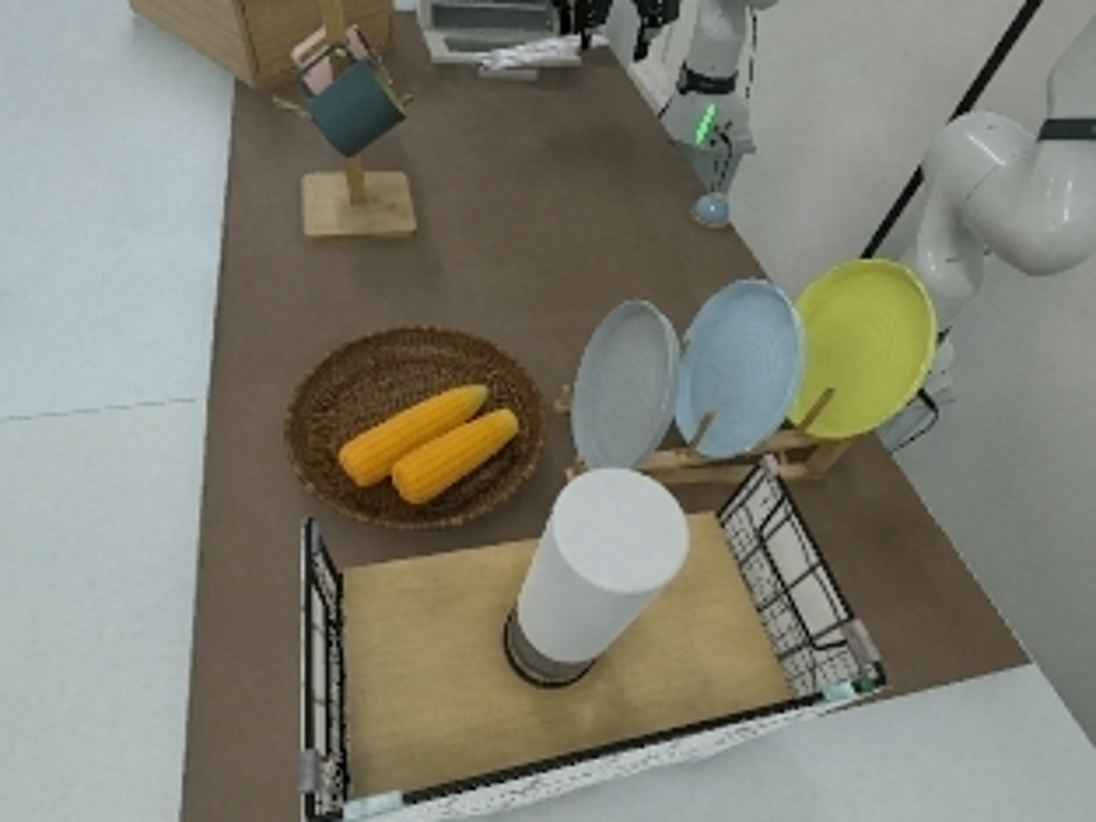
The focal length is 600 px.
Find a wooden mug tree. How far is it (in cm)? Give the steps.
Position in the image: (330, 218)
Opposite edges: (305, 202), (409, 193)
Span in pixels = √((409 - 305)² + (202 - 193)²) = 104 px
True span ≈ 15.5 cm
Depth = focal length · true span / span in pixels = 600 · 15.5 / 104 = 89.4 cm
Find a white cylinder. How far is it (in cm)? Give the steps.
Position in the image: (569, 589)
Opposite edges: (548, 521), (644, 608)
Span in pixels = √((644 - 548)² + (608 - 521)²) = 130 px
True span ≈ 5.7 cm
Depth = focal length · true span / span in pixels = 600 · 5.7 / 130 = 26.3 cm
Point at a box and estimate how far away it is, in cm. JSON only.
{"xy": [390, 676], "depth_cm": 38.5}
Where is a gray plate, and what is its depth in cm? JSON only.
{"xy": [618, 404], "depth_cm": 63.9}
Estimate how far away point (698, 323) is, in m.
0.681
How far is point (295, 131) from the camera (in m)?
1.034
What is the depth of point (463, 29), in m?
1.296
